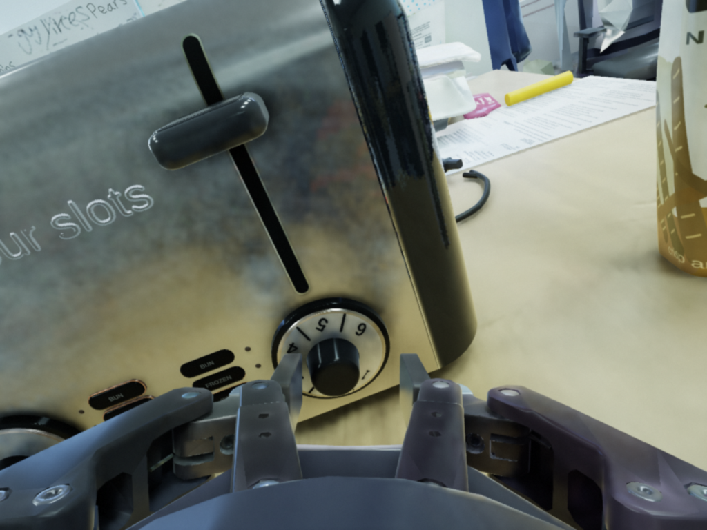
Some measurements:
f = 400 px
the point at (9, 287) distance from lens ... 5.6 inches
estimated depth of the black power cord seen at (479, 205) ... 13.4 inches
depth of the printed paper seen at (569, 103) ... 20.1 inches
